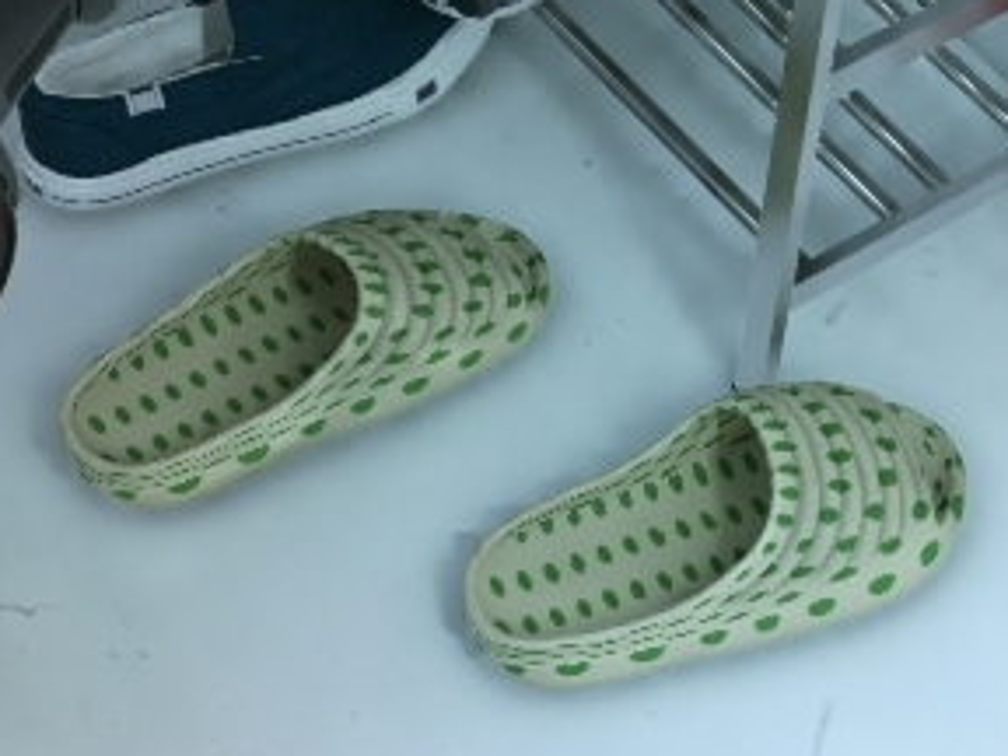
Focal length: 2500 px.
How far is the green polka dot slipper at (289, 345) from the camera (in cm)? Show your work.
Real size: about 25.2 cm
Opposite edges: (63, 444), (529, 241)
Size in the image = sqrt((529 - 63)^2 + (444 - 241)^2) = 508 px
Distance = focal length * real size / size in the image = 2500 * 25.2 / 508 = 124.0 cm
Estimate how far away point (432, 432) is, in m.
1.217
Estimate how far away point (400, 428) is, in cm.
121.7
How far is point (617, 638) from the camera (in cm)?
111.4
